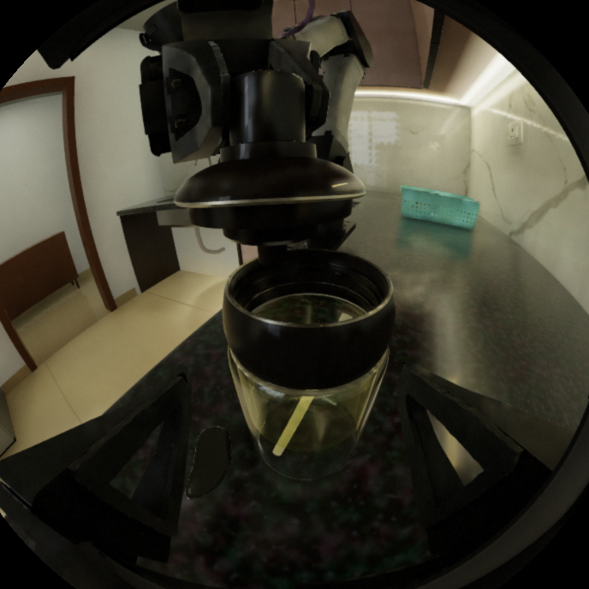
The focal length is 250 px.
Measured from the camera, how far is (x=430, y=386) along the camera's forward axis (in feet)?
0.220

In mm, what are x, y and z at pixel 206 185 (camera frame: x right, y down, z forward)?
(-18, -23, 46)

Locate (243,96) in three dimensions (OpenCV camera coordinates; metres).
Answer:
(-0.012, -0.050, 0.047)

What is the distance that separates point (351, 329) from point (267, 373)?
2.5cm

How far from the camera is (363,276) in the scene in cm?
9.1

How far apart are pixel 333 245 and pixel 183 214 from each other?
1460 mm

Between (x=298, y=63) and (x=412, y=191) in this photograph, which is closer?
(x=298, y=63)

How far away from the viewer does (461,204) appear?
568 millimetres

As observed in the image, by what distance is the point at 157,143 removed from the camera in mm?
109

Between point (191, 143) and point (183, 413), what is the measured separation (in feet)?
0.357

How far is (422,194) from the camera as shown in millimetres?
610

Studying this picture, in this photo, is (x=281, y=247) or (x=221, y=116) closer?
(x=221, y=116)

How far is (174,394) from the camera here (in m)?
0.078

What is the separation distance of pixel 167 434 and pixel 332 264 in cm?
9.6

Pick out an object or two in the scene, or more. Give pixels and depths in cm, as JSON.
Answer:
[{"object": "teal plastic basket", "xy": [407, 195], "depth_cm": 63.3}, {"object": "black lid", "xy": [272, 196], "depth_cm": 4.4}, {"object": "glass jar", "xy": [285, 372], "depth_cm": 6.0}]

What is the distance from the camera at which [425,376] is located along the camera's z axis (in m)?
0.074

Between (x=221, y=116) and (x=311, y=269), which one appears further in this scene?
(x=311, y=269)

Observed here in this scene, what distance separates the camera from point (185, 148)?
0.087m
